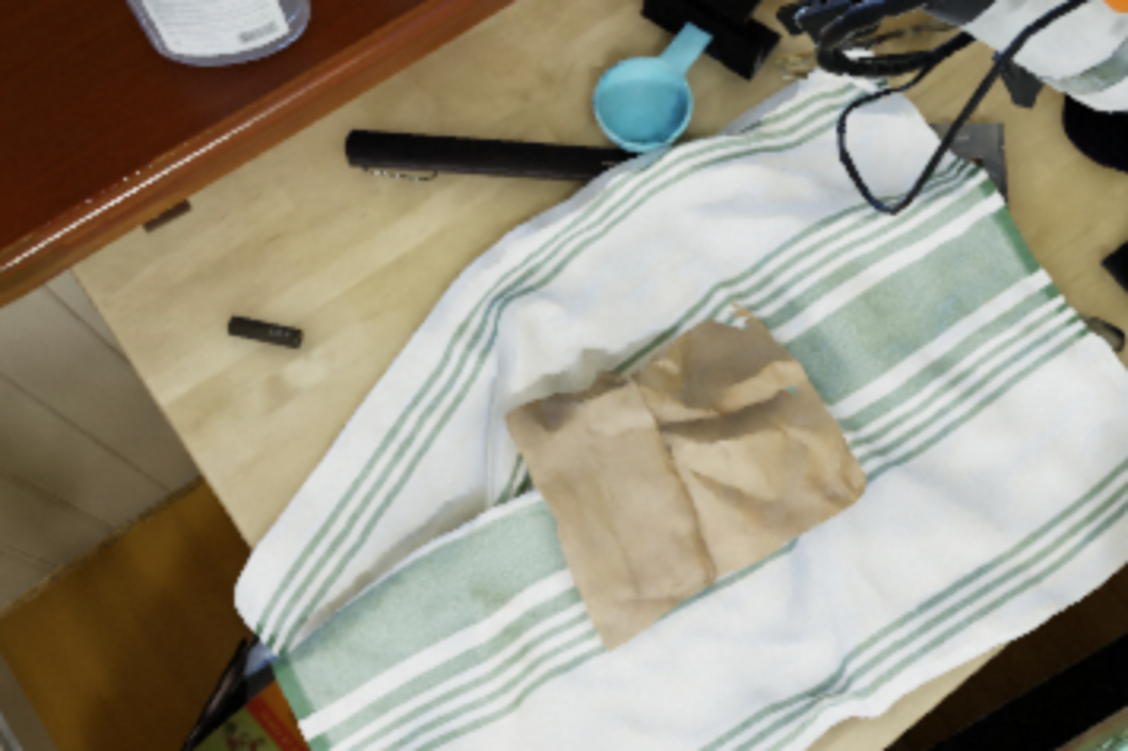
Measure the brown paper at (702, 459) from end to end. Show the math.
True span ~ 20.0 cm
Edges: (557, 532), (820, 401)
Apparent span = sqrt((820 - 557)**2 + (532 - 401)**2) = 294 px
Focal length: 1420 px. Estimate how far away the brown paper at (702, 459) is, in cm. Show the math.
Distance from the camera = focal length * true span / apparent span = 1420 * 20.0 / 294 = 96.6 cm
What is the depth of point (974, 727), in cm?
169.9
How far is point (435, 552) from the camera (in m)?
0.90
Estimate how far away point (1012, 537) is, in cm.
95.4
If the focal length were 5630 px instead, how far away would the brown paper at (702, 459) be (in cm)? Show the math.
Distance from the camera = focal length * true span / apparent span = 5630 * 20.0 / 294 = 383.0 cm
